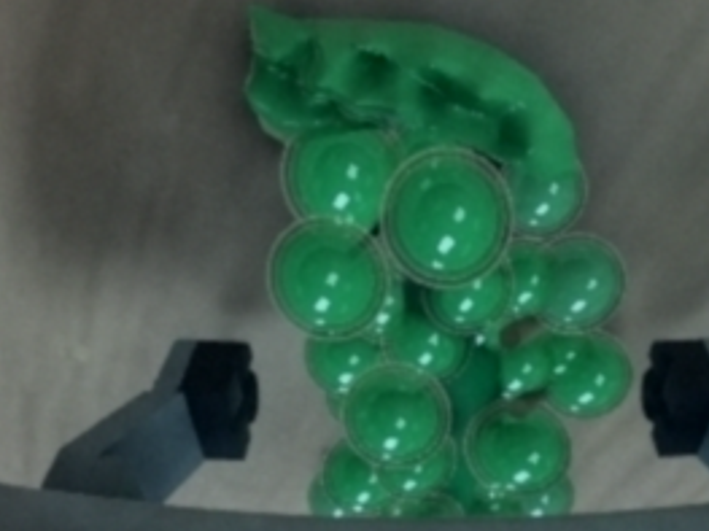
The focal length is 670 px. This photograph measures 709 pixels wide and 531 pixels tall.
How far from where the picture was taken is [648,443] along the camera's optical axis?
157 mm

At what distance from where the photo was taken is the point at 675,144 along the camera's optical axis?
0.373 feet

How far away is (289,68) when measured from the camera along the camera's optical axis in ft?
0.340

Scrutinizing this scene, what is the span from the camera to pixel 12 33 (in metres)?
0.115

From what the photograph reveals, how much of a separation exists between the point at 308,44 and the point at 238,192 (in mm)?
37

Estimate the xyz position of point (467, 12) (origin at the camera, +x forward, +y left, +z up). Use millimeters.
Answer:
(106, -19, 43)

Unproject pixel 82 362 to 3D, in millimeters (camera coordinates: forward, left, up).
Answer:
(160, 70, -25)

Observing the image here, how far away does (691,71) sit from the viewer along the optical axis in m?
0.106

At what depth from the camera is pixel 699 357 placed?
0.110 meters

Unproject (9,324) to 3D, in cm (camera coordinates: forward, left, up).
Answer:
(15.6, 9.0, -1.5)

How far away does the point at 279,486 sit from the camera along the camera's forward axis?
0.178 meters

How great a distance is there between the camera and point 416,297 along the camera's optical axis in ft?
0.385

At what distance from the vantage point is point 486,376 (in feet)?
0.411
